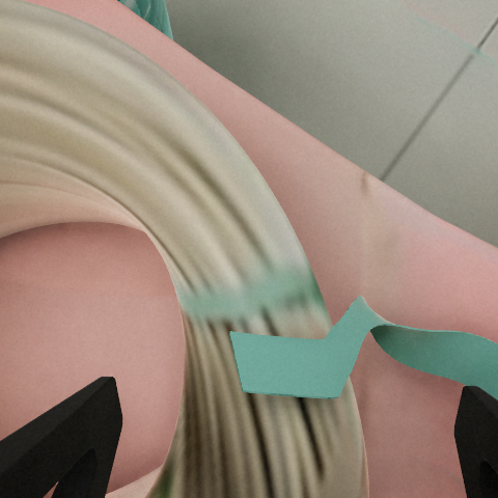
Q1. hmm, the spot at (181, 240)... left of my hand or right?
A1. Left

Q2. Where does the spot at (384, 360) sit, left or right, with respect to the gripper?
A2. Right

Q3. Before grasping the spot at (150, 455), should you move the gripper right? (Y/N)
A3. N

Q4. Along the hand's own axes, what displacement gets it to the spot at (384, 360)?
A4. 31 millimeters right; 26 millimeters down; 47 millimeters forward

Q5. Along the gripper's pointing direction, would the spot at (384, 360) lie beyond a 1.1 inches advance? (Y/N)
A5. Y

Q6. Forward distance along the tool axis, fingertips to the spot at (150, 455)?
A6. 28 millimeters

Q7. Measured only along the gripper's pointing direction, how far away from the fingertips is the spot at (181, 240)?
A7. 11 millimeters

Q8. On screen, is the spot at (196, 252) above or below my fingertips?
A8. Above

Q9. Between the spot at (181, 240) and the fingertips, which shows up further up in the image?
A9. The spot at (181, 240)

